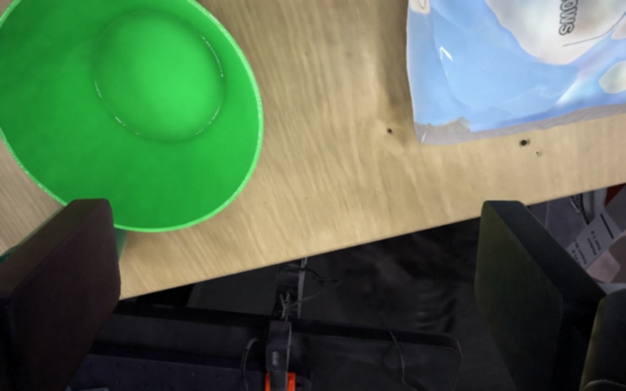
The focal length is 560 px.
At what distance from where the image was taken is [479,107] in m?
0.313

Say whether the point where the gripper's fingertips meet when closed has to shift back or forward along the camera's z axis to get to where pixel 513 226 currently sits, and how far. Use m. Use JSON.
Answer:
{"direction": "back", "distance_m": 0.025}

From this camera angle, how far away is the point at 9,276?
0.075m

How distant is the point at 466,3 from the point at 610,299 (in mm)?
233

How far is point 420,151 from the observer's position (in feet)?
1.283

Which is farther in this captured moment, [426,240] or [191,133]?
[426,240]

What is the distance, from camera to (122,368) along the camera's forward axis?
54.3 centimetres

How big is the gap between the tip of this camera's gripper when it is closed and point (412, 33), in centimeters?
23.5

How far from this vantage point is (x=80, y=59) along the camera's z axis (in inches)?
14.15

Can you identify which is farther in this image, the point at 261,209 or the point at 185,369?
the point at 185,369

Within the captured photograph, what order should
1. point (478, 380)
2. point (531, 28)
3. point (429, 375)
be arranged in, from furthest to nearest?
point (478, 380), point (429, 375), point (531, 28)

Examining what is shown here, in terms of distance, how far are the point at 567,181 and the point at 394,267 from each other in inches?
38.89

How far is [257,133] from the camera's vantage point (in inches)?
12.66

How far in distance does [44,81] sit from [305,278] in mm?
1100

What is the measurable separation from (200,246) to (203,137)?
0.330 feet

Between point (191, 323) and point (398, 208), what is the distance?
235 millimetres

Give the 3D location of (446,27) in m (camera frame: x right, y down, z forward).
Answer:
(0.069, -0.087, 0.289)

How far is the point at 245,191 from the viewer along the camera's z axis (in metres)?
0.416

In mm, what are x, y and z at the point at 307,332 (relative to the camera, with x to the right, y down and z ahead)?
(-5, 127, 519)

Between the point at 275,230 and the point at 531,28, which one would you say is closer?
the point at 531,28

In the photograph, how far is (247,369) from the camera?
1.744 feet

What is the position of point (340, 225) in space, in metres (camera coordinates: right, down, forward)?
(0.021, 0.023, 0.426)

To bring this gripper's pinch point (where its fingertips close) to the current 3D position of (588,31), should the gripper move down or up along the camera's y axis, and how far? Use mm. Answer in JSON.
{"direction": "up", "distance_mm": 89}

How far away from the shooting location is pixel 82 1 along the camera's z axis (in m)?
0.322

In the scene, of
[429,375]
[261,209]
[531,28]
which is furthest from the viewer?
[429,375]

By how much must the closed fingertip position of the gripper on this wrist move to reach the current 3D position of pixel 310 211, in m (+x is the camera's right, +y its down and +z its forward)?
(0.001, 0.004, 0.306)

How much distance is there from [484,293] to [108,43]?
0.326 m
